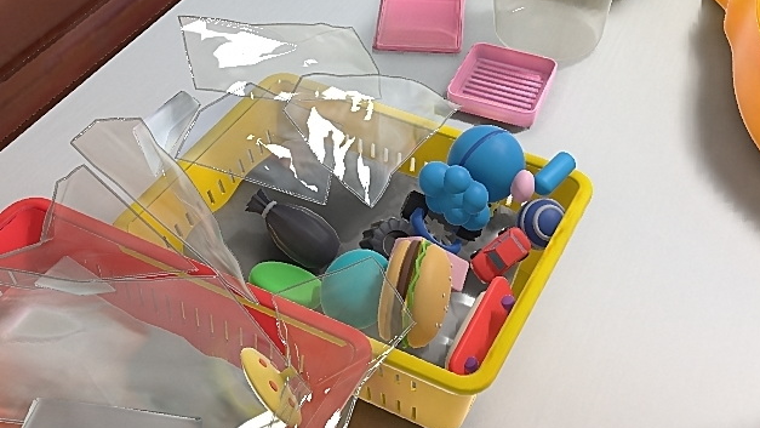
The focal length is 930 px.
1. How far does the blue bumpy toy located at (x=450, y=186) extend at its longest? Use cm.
about 3.3cm
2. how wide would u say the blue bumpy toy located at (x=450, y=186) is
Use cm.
about 2.0cm
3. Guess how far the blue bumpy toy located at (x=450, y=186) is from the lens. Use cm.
about 34.8cm
